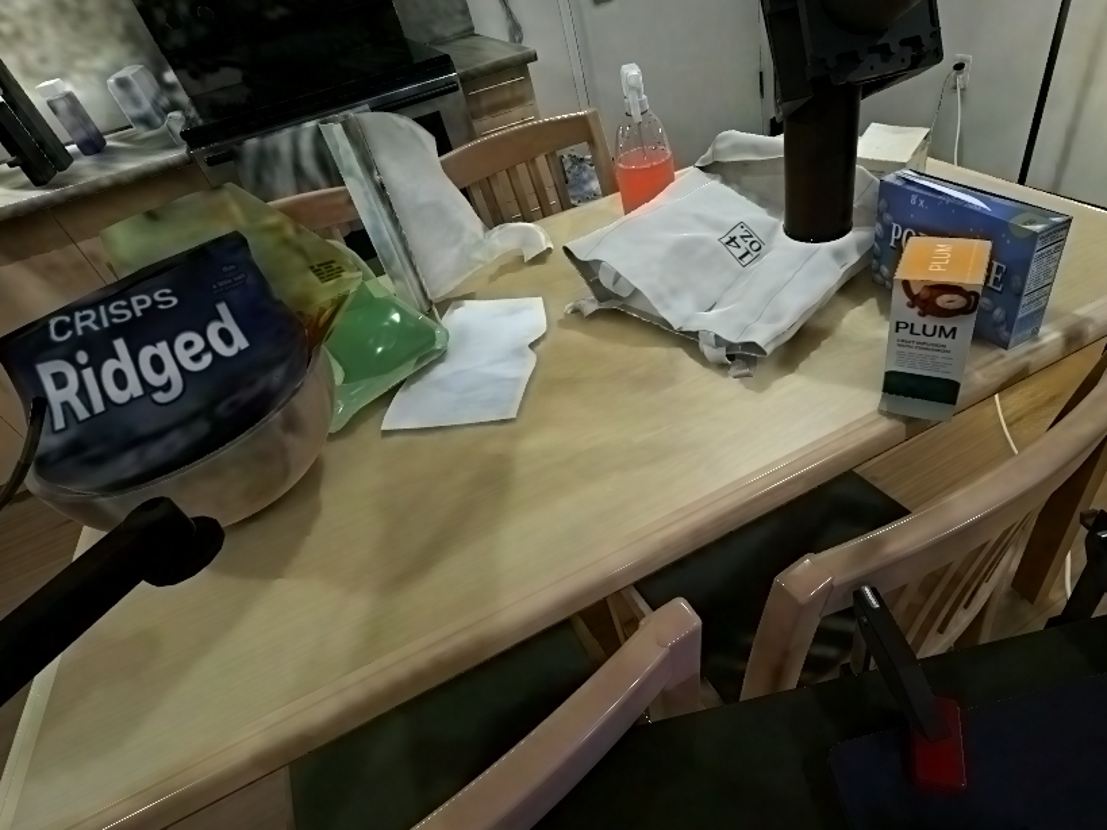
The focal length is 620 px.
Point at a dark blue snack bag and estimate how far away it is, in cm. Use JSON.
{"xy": [154, 404], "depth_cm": 48.8}
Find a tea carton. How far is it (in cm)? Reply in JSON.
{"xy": [930, 321], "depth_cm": 56.4}
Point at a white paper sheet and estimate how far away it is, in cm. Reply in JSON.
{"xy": [506, 331], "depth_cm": 84.8}
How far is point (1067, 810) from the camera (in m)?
0.308
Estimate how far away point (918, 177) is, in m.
0.699
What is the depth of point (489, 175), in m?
1.215
